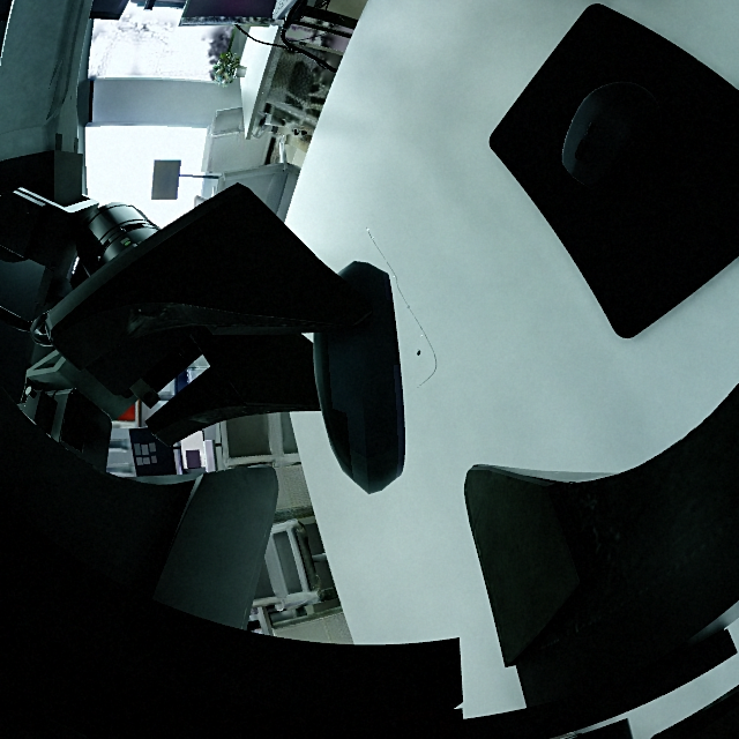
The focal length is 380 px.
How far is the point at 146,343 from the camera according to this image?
15.6 cm

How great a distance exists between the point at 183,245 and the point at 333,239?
2.074ft

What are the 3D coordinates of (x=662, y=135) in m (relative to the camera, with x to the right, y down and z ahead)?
(0.215, -0.172, 0.181)

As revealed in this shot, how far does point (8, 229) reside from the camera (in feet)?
0.429

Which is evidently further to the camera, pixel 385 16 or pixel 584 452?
pixel 385 16

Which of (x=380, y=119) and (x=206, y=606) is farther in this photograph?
(x=380, y=119)

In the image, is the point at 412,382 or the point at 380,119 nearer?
the point at 412,382

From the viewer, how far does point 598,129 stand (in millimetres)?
200

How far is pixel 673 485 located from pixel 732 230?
0.833ft

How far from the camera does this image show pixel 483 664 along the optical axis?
362 mm

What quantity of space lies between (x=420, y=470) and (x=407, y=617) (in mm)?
268

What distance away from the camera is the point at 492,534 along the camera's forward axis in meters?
0.089

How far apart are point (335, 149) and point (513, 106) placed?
498 millimetres

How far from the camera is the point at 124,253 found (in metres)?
0.123

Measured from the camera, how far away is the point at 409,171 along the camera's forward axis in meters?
0.479

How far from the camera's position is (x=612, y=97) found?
182 millimetres

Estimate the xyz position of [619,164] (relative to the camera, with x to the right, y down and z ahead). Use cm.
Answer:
(18.1, -14.8, 20.4)

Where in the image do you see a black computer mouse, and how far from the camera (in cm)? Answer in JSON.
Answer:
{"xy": [601, 147], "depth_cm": 20.5}
